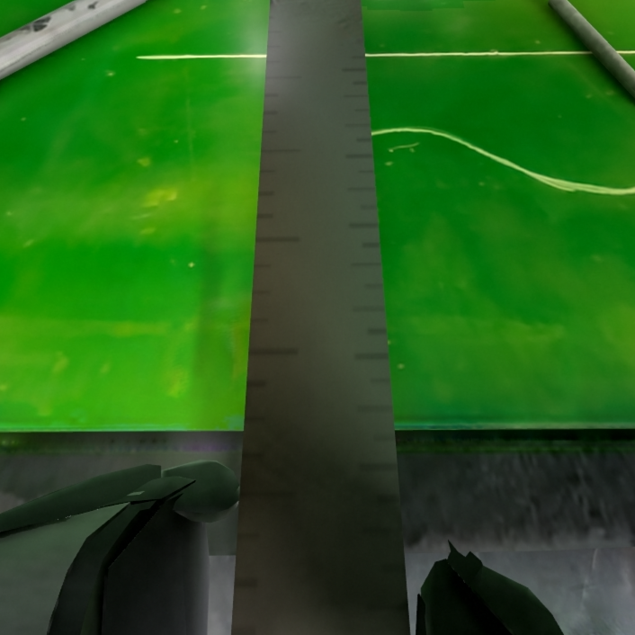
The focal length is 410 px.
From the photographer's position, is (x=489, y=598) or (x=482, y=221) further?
(x=482, y=221)

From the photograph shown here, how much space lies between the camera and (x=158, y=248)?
0.456 ft

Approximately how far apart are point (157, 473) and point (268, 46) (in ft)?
0.368

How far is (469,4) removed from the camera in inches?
6.78

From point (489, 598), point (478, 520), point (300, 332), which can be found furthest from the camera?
point (478, 520)

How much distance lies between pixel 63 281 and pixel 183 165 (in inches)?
2.28

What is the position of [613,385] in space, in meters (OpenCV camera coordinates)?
(0.088, 0.019, 0.124)

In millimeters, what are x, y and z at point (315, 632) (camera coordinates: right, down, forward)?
(0, 49, 72)

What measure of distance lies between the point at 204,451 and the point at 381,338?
0.074 meters

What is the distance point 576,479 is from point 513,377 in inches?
1.32

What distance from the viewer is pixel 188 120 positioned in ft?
0.507

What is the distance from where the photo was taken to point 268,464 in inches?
3.10

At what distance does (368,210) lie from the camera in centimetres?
9.3

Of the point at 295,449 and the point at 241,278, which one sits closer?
the point at 295,449

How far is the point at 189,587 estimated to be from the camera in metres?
0.057

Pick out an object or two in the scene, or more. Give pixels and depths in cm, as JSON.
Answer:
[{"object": "ruler", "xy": [315, 520], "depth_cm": 7.6}]

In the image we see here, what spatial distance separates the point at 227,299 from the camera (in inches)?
5.26

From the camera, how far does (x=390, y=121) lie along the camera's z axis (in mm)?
153
